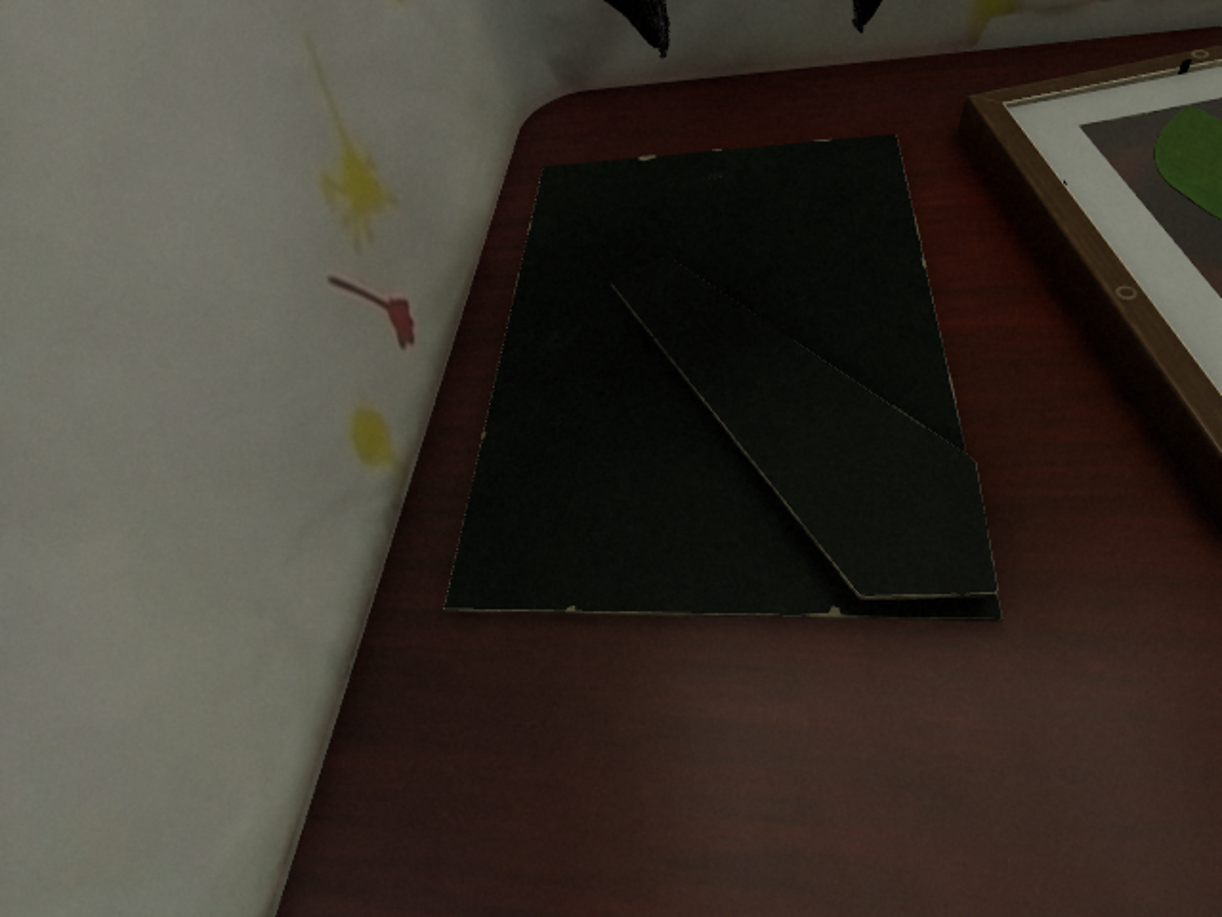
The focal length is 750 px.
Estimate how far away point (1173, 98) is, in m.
0.368
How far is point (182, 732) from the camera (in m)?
0.214
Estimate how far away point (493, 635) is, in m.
0.285
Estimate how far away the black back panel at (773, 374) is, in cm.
33.5
